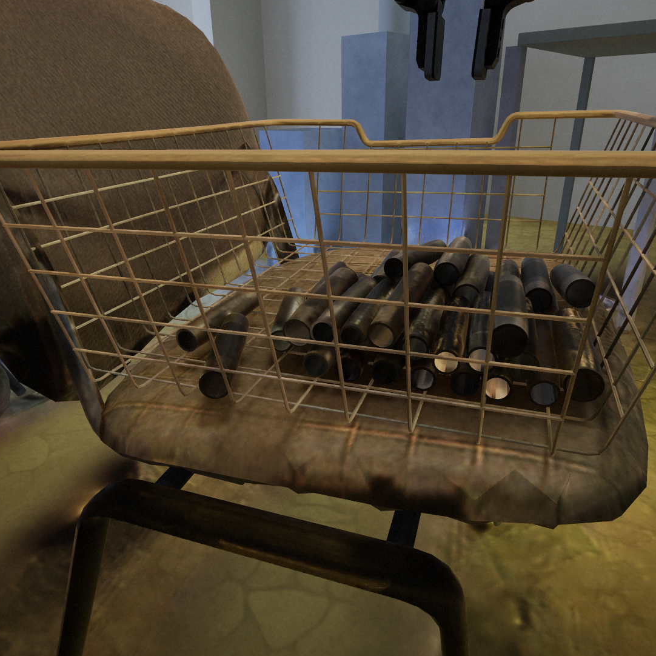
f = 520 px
Which one is more distant from the lens: the point at (125, 96) or the point at (182, 40)? -> the point at (182, 40)
Check whether the distance from the camera to the dark grey pipe nipple @ (577, 285) exceeds 20 cm. Reply YES or NO. -> YES
What's the camera depth reading for the point at (26, 113)? Round it. -> 41 cm
